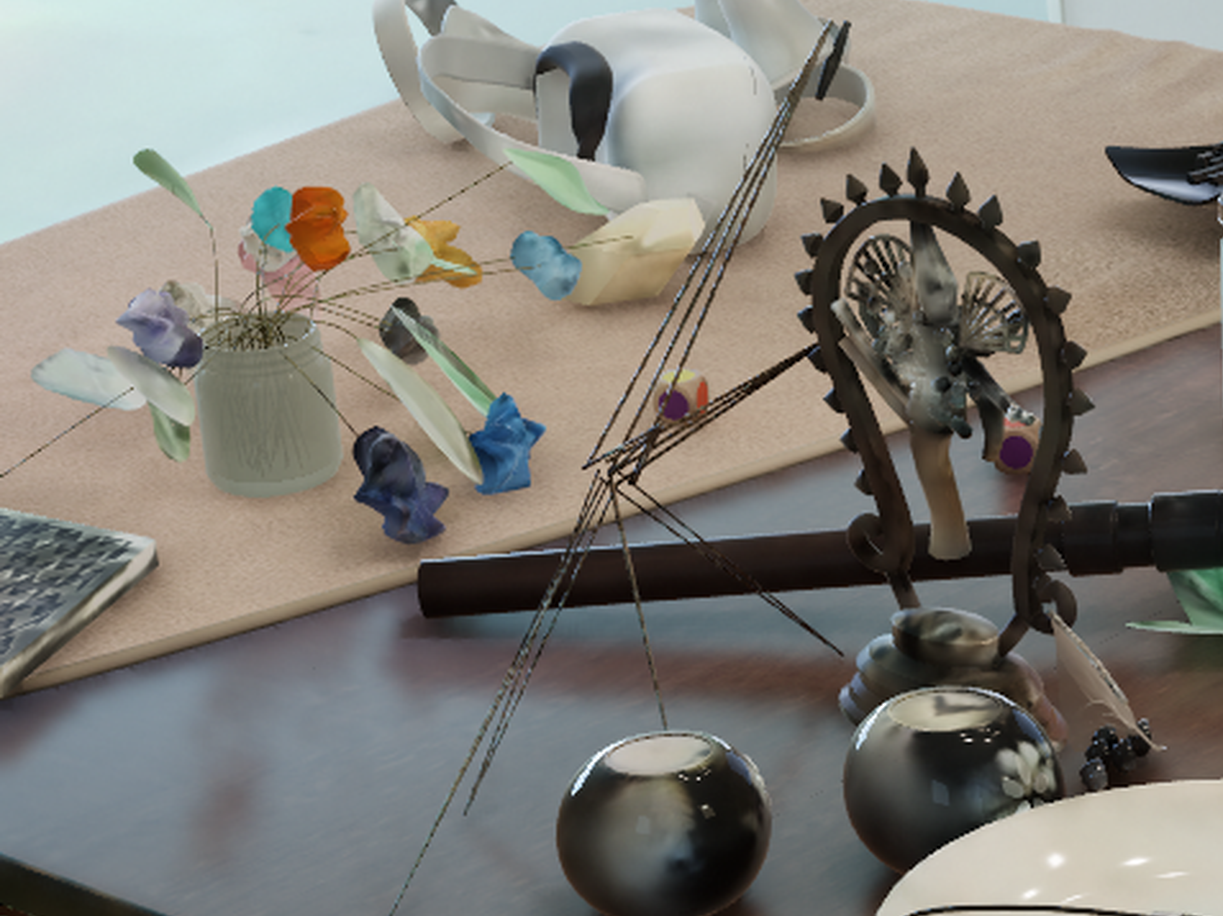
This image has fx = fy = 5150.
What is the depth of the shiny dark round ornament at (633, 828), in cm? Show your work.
True size ≈ 7.6 cm
Edges: (557, 828), (771, 828)
Size in the image = 771 − 557 = 214 px
Distance from the camera = focal length × true size ÷ size in the image = 5150 × 7.6 ÷ 214 = 182.9 cm
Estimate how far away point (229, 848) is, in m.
1.912
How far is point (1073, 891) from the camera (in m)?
1.788
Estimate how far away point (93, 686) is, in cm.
206.8
